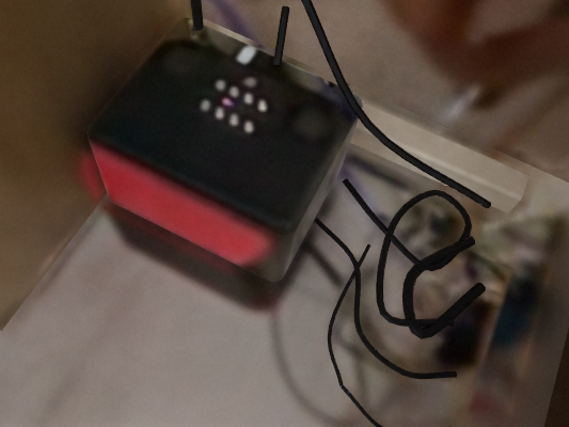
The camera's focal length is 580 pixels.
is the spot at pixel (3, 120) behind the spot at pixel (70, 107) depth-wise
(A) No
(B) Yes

A

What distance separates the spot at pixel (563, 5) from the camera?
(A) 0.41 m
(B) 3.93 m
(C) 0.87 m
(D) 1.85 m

A

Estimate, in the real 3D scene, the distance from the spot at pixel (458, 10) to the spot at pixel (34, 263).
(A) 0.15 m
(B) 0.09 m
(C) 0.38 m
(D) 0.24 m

C

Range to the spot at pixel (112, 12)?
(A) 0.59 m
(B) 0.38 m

B

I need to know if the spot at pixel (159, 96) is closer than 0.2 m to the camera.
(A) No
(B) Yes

A

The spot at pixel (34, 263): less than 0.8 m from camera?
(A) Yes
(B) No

A

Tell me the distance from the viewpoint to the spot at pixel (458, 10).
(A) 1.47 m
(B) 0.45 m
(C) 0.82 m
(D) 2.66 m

B

